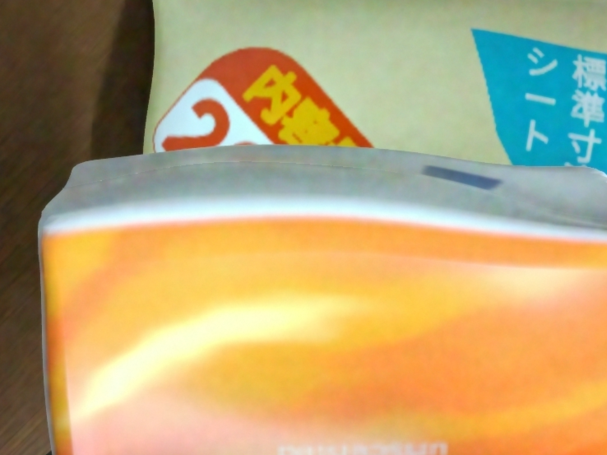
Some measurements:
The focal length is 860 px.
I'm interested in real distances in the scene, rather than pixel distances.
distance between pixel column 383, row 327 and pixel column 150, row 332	19 mm.
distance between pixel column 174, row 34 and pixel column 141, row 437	101 mm.
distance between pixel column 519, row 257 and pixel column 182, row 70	104 mm.
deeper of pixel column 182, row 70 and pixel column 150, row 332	Pixel column 182, row 70.
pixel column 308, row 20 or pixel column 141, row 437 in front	Pixel column 141, row 437.
